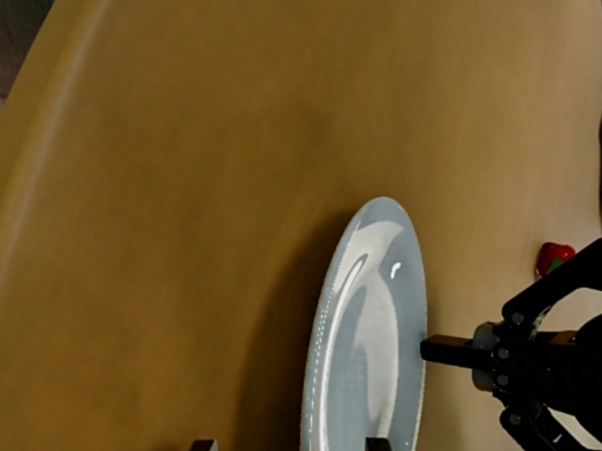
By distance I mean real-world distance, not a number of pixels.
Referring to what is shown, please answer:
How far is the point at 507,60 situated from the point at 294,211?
0.277 meters

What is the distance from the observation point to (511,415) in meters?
0.258

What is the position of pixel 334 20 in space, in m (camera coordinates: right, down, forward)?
(0.014, -0.083, 0.229)

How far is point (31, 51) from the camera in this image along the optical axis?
0.151m

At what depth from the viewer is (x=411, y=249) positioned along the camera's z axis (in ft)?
0.883

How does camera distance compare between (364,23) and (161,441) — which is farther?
(364,23)

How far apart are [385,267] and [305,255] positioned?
0.164 feet

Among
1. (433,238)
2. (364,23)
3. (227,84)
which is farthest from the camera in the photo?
(433,238)

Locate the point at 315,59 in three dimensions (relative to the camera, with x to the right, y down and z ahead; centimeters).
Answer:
(0.6, -6.5, 21.9)

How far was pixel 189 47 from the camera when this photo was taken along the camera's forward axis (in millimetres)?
167

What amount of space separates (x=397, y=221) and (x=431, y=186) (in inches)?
2.81

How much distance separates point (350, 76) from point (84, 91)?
12.9 cm

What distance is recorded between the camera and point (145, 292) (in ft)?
0.509

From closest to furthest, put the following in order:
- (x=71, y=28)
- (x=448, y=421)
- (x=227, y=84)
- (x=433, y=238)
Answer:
(x=71, y=28) < (x=227, y=84) < (x=433, y=238) < (x=448, y=421)

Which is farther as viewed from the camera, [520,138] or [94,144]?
[520,138]

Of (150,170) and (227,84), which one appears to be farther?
(227,84)

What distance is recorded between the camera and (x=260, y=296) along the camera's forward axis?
195 millimetres

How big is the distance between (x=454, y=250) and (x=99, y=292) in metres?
0.243

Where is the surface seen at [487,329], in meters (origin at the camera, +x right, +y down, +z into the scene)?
(0.091, 0.051, 0.270)

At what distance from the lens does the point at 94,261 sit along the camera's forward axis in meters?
0.142

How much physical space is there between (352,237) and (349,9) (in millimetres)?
105

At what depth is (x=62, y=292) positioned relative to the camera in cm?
13.5

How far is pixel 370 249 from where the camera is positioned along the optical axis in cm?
22.1
